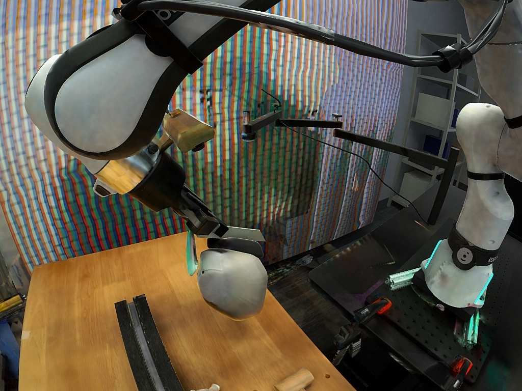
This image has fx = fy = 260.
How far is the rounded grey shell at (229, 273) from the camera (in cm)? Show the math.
True size ≈ 11.3 cm
Edges: (197, 274), (267, 272)
Size in the image = √((267 - 197)² + (274 - 272)²) = 70 px
Depth = focal length × true size / size in the image = 260 × 11.3 / 70 = 42.0 cm
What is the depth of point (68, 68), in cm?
12.4
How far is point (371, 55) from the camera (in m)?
0.11
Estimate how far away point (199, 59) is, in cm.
15.6
